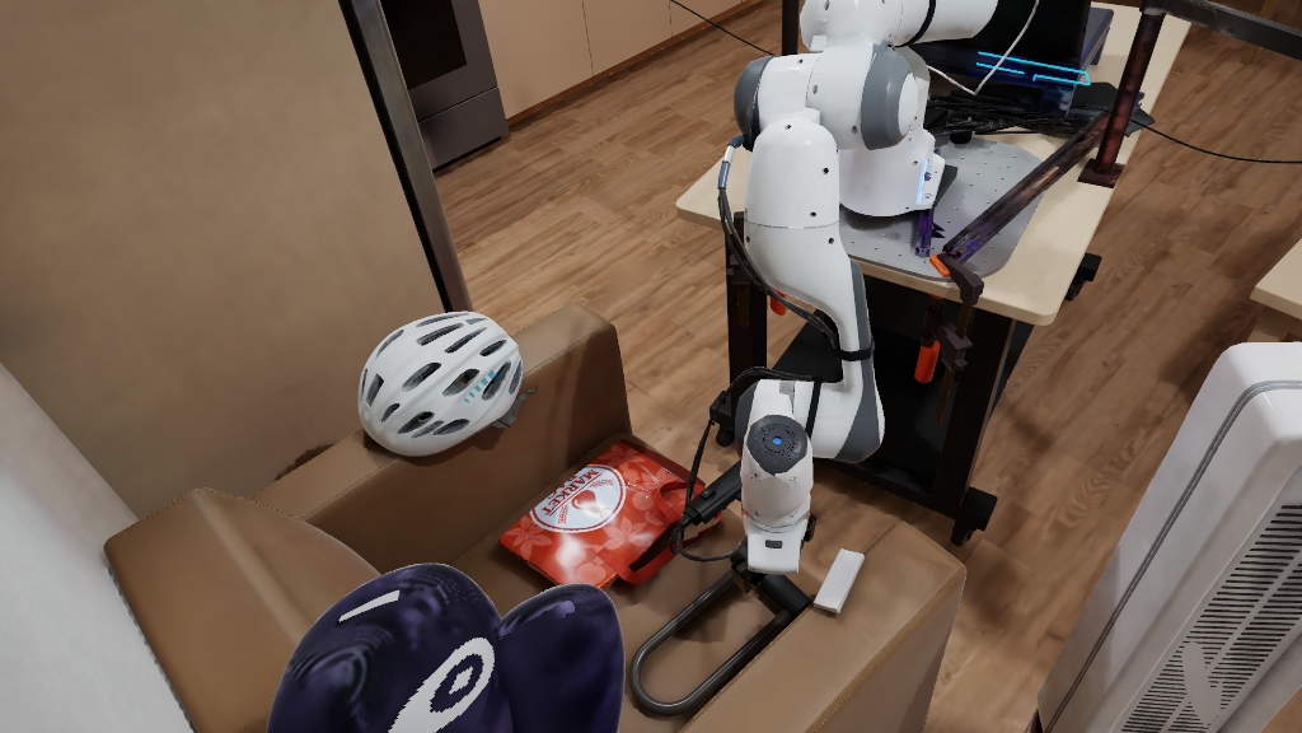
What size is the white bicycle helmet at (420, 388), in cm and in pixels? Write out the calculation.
Actual size ≈ 24.2 cm
Endpoints: (358, 411), (519, 353)
Size in the image = √((519 − 358)² + (411 − 353)²) = 171 px
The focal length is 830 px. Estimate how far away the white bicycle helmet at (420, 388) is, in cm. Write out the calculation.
Depth = focal length × actual size / size in the image = 830 × 24.2 / 171 = 117.5 cm
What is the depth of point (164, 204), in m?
1.302
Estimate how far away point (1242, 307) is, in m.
2.243
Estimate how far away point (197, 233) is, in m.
1.358
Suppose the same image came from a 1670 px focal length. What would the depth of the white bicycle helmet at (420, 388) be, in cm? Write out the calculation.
Depth = focal length × actual size / size in the image = 1670 × 24.2 / 171 = 236.3 cm
